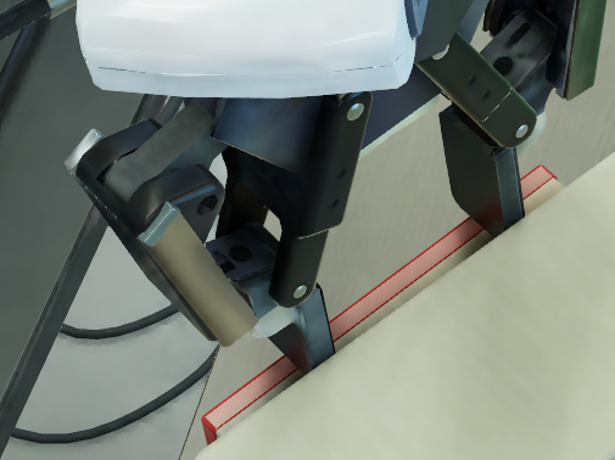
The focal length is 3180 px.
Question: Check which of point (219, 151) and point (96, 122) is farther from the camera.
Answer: Point (96, 122)

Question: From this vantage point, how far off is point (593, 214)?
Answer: Around 80 centimetres

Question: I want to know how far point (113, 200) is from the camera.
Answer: Around 71 centimetres

